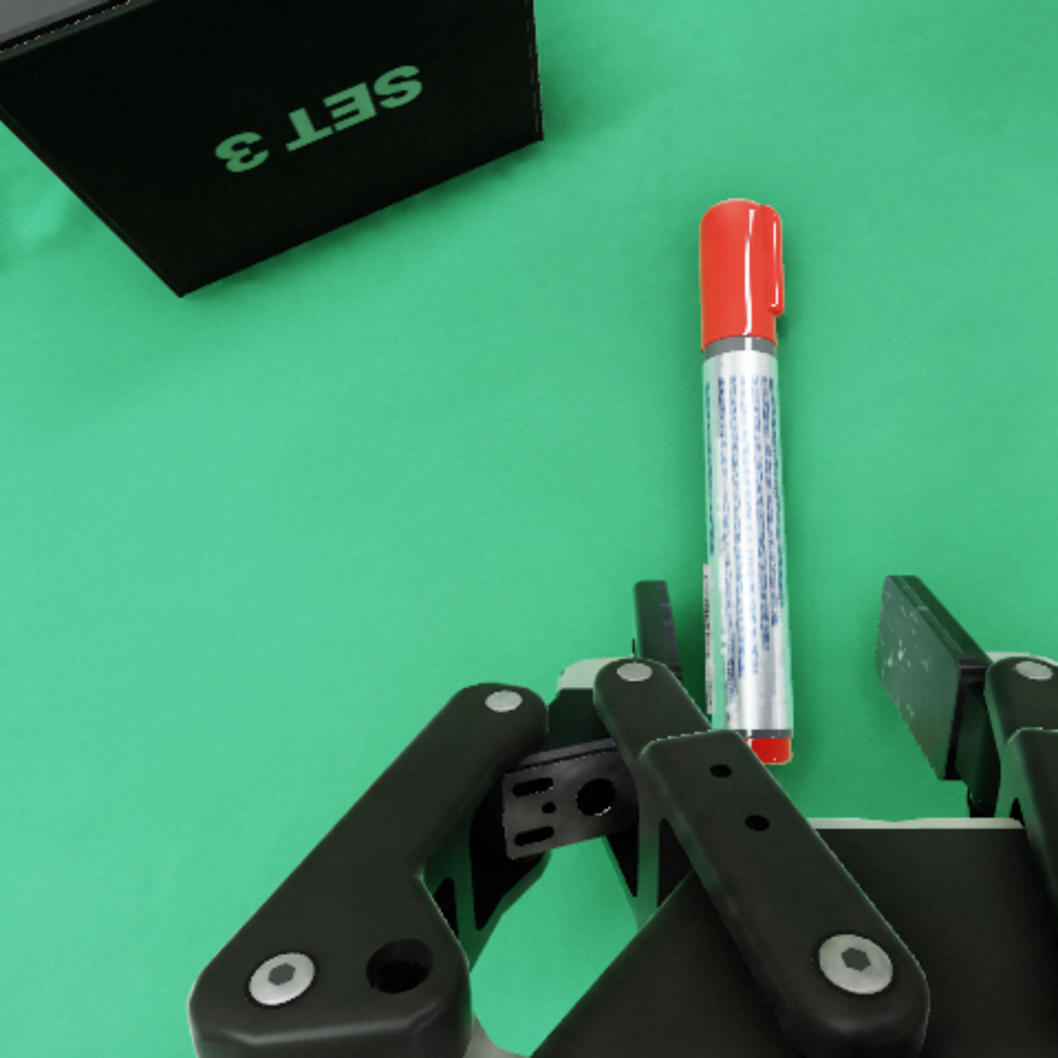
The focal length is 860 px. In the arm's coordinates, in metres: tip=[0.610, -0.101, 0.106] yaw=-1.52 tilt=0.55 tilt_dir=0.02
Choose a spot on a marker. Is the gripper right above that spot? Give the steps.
Marker: pixel (757, 613)
Spot straight below the gripper: (761, 621)
Gap right in the image ≈ 0.000 m
Gap up in the image ≈ 0.001 m
Image right, in the arm's axes = (cos(yaw), sin(yaw)) = (cos(-1.52), sin(-1.52)) = (0.051, -0.999)
Image up, in the arm's axes = (-sin(yaw), cos(yaw)) = (0.999, 0.051)
Move = gap right · image right + gap up · image up = 0.000 · (0.051, -0.999) + 0.001 · (0.999, 0.051) = (0.001, 0.000) m
Goal = tip + move = (0.610, -0.101) + (0.001, 0.000) = (0.611, -0.101) m
Length of the move = √(0.001² + 0.000²) = 0.001 m
Lined up (within 0.02 m)? 0.001 < 0.02, so yes
